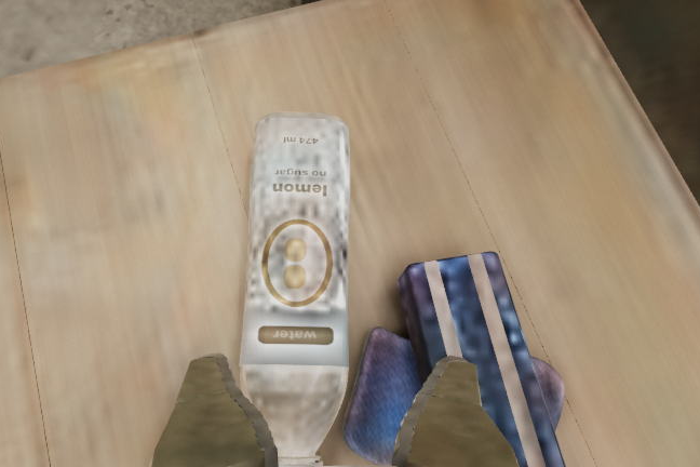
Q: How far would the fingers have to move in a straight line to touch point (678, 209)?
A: 11.5 inches
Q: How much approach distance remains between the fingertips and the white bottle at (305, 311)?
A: 2.2 inches
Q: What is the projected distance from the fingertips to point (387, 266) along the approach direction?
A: 5.0 inches
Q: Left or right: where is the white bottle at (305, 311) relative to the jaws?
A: left
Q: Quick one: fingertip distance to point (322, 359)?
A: 1.8 inches
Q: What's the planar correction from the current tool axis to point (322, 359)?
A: left by 0.2 inches, down by 0.6 inches
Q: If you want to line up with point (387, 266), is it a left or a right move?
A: right
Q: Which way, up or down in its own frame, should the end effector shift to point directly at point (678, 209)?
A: up
